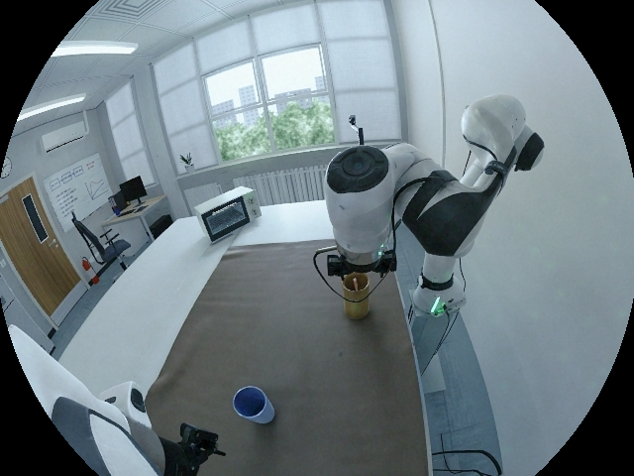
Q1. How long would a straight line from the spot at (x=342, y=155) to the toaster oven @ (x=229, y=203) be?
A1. ~109.0 centimetres

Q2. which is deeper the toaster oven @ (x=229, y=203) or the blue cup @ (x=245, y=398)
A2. the toaster oven

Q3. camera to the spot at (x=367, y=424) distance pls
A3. ~37.5 centimetres

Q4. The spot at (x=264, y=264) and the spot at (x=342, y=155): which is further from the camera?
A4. the spot at (x=264, y=264)

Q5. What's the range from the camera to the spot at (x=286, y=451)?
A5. ~33.6 centimetres

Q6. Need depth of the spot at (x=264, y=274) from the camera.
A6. ~90.6 centimetres

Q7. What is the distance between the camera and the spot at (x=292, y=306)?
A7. ~73.5 centimetres

